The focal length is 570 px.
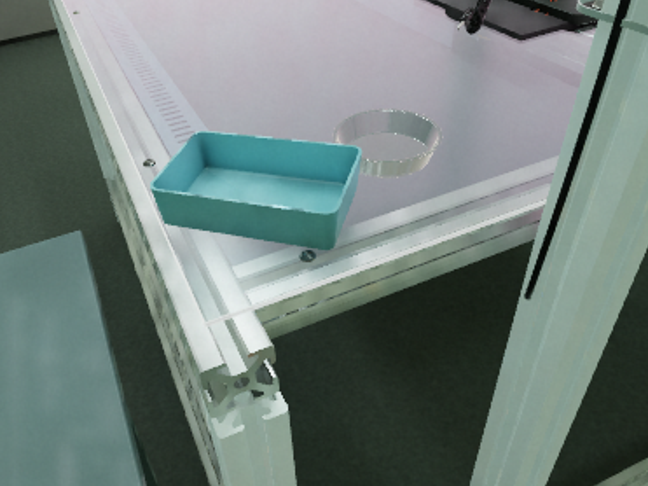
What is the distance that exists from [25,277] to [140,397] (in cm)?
73.6

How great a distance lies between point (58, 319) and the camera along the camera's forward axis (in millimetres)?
449

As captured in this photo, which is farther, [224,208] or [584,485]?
[584,485]

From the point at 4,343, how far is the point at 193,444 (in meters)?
0.714

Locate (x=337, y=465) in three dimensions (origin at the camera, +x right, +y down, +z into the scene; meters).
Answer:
(0.020, 0.402, 1.047)

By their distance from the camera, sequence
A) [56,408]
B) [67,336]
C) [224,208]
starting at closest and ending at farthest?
[224,208]
[56,408]
[67,336]

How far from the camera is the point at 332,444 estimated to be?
107.8 centimetres

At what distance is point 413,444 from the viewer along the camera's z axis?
42.52 inches

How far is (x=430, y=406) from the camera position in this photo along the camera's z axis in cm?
114.2

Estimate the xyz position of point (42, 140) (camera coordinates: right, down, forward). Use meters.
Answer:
(-1.056, -0.382, 2.006)

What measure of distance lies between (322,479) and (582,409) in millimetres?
510

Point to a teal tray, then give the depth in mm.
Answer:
(205,198), 329 mm

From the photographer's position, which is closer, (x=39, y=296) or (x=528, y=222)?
(x=528, y=222)

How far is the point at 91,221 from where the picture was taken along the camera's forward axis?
5.315ft

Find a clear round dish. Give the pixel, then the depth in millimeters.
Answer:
(395,135), 433 millimeters

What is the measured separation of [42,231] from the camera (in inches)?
62.47

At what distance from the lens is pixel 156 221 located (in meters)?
0.367

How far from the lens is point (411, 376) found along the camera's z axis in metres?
1.195

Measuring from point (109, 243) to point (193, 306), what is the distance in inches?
52.84
